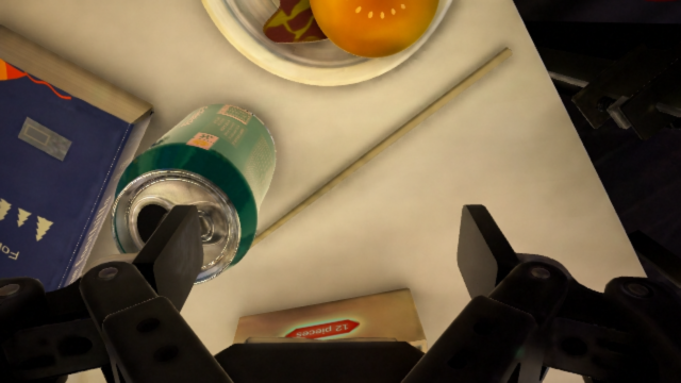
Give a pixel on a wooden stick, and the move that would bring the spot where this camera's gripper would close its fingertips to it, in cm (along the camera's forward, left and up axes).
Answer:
[447,96], offset (13.7, -7.1, 6.8)

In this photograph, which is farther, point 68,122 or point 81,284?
point 68,122

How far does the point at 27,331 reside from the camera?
0.324 feet

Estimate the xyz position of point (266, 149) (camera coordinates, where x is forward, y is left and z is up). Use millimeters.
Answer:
(278, 43, 25)

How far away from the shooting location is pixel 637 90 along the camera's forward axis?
0.685 ft

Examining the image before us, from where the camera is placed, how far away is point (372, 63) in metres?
0.281

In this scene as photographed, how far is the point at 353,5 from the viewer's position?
249 millimetres

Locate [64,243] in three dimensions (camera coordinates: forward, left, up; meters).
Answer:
(0.285, 0.165, -0.031)

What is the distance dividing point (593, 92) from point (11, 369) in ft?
0.849

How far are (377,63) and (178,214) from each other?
17.8 cm

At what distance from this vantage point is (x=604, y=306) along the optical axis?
103 mm

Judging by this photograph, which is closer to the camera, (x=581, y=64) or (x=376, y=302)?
(x=581, y=64)

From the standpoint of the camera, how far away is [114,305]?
0.095m

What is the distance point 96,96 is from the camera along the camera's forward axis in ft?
0.886

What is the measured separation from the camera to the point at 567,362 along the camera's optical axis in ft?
0.346

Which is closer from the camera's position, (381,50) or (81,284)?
(81,284)

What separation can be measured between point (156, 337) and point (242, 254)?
13.9cm

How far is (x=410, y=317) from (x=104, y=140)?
0.716 ft
